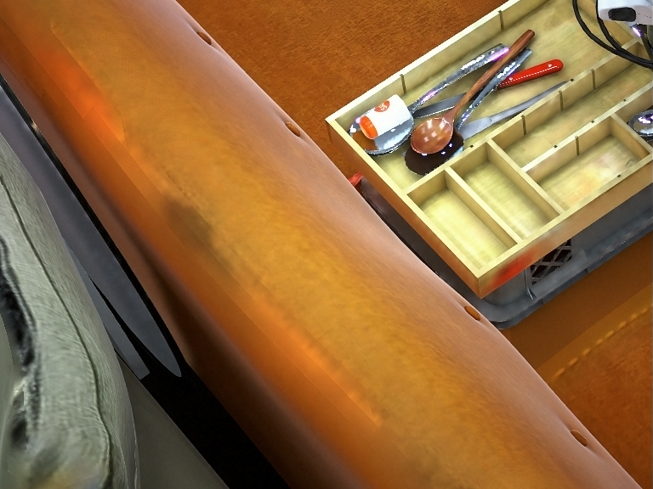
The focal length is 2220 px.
> Please tell me the depth of the red handled utensil at column 514, row 81 as seen from the camera. [m] A rough figure will do.
2.7 m
> Distance of the brown spoon at column 434, row 142 from the lens (m)? A rough figure will do.
2.6 m
> What's the camera depth reading for the white shaker at column 391, row 112 (m)? A rough figure will do.
2.6 m
> Pick the nearer of the spot at column 13, row 234 and the spot at column 453, row 214.
the spot at column 13, row 234
> Does the spot at column 593, row 145 fall at a range of less than 1.1 m from the camera?
no
> What's the range from the camera to the spot at column 229, row 471 (m)? A rough figure will do.
3.0 m
> the depth at the spot at column 123, row 289 (m)? A rough figure will do.
2.7 m
> Camera distance of the spot at column 167, row 356 (m)? A rough figure will do.
2.9 m
